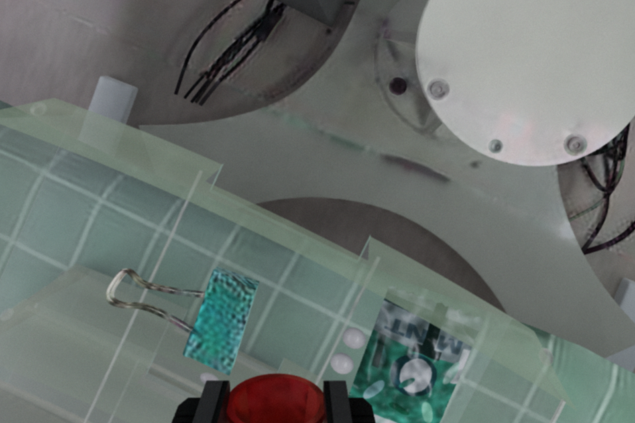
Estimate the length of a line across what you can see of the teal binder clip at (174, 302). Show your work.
Actual span ≈ 5.6 cm
Endpoints: (112, 280), (245, 328)
Apparent span = √((245 - 112)² + (328 - 280)²) = 141 px
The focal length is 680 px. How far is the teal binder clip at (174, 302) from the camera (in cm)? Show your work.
Depth = focal length · actual span / apparent span = 680 · 5.6 / 141 = 27.0 cm
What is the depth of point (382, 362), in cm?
25.3
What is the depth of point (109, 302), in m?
0.263
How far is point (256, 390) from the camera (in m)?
0.215
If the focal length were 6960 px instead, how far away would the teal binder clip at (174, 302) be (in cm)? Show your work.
Depth = focal length · actual span / apparent span = 6960 · 5.6 / 141 = 276.4 cm
